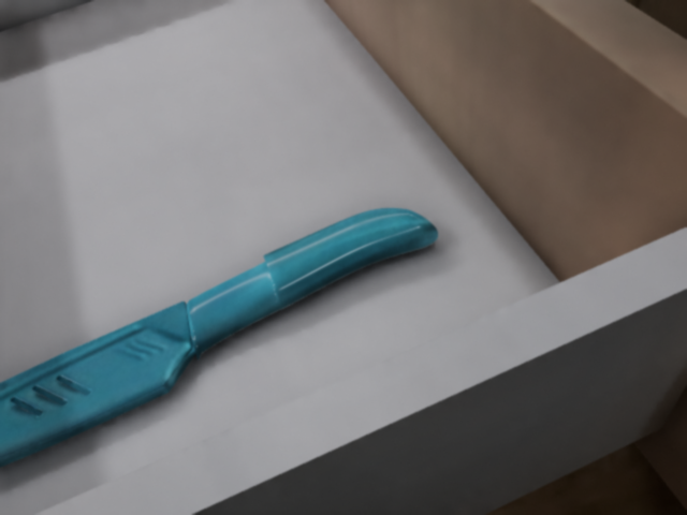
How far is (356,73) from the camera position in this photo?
29.8cm

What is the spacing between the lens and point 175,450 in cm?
18.9

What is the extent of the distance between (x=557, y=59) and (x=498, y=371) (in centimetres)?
9.0

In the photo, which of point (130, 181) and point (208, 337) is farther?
point (130, 181)

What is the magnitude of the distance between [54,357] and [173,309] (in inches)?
1.66

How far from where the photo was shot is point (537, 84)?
173 mm

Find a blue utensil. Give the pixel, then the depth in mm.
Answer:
(254,299), 210 mm

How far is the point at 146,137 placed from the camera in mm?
291

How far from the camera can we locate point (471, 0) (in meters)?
0.189

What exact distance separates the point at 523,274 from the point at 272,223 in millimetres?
96

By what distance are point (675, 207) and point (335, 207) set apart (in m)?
0.130

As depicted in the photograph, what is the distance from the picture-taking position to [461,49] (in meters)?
0.210

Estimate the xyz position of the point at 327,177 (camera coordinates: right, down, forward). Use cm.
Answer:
(-0.6, -3.3, 25.5)

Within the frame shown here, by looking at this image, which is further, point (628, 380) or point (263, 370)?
point (263, 370)

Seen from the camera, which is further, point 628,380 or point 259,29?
point 259,29

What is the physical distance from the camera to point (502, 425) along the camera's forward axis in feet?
0.429

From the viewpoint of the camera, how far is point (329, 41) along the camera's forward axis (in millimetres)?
319

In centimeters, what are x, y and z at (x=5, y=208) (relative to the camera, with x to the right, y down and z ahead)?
(-14.8, -2.1, 27.4)
